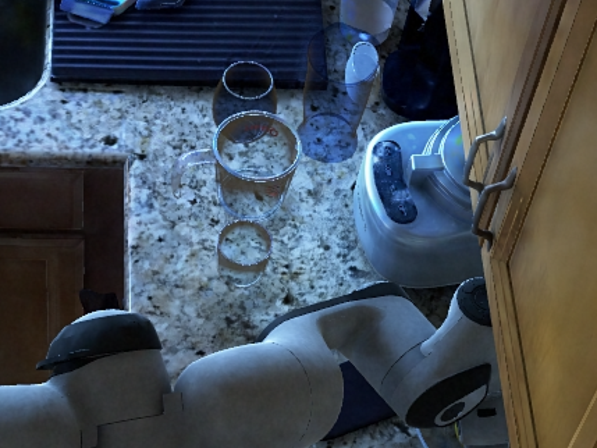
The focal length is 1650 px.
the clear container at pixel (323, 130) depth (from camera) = 7.4 feet.
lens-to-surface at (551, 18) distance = 4.5 feet.
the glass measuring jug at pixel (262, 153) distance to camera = 7.4 feet.
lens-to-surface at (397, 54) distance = 7.9 feet.
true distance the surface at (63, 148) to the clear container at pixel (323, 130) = 1.2 feet.
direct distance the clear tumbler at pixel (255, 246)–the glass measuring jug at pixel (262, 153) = 0.5 feet.
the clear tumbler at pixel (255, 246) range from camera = 7.1 feet.
